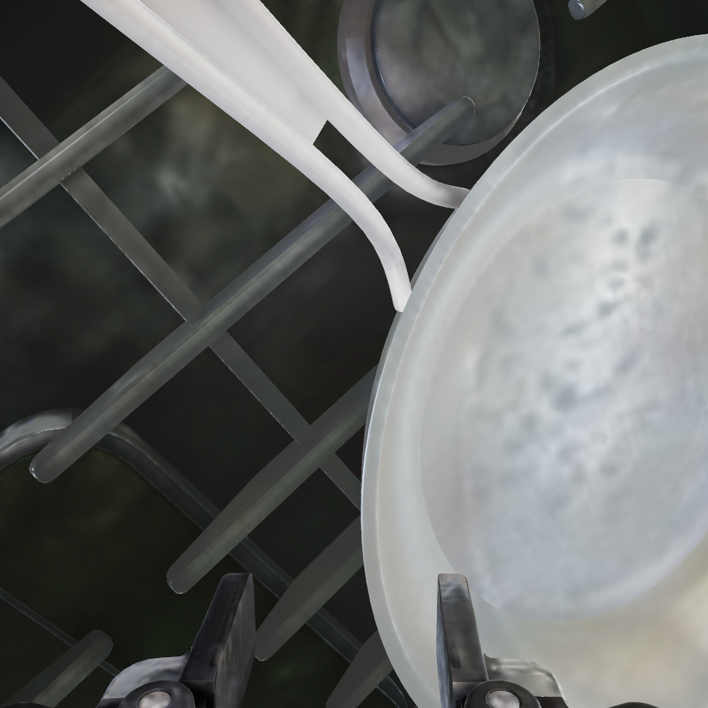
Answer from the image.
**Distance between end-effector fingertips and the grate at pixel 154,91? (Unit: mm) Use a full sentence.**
Right now, the grate at pixel 154,91 is 142 millimetres from the gripper tips.

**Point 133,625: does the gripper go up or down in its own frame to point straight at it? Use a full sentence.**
To aim directly at point 133,625, the end effector must shift, in its own frame, down.

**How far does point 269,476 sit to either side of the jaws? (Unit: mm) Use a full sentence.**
The left-right offset of point 269,476 with respect to the end effector is 30 millimetres left.

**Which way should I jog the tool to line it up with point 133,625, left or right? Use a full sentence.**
To reach point 133,625, the hand has to go left.

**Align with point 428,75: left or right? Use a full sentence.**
Measured against the claw, point 428,75 lies right.

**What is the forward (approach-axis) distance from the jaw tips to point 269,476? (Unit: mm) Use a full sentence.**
Only counting the approach direction, point 269,476 is forward of the fingertip plane by 76 millimetres.

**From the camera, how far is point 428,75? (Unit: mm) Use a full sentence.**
The camera's distance to point 428,75 comes out to 239 millimetres.

